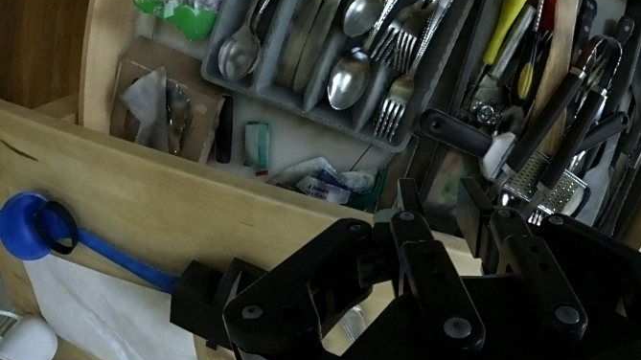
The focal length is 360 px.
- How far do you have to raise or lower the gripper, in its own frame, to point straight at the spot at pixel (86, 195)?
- Down: 0.049 meters.
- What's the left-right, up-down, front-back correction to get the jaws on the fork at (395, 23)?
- Left: 0.001 meters, then up: 0.090 meters, then forward: 0.268 meters.
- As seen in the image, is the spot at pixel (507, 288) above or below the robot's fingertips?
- Below.
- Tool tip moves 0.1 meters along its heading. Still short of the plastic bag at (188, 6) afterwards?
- Yes.
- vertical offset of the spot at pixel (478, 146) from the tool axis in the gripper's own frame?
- Down: 0.044 meters.
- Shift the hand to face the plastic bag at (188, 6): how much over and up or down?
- Left: 0.223 meters, then up: 0.121 meters.
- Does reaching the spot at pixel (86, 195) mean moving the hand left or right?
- Left.
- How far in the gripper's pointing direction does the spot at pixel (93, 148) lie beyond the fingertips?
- Roughly 0.102 meters.
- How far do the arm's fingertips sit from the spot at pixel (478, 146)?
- Roughly 0.252 meters.
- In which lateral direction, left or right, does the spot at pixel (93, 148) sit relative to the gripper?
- Left.
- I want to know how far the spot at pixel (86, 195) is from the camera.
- Roughly 0.284 meters.
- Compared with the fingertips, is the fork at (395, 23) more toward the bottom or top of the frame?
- Top.
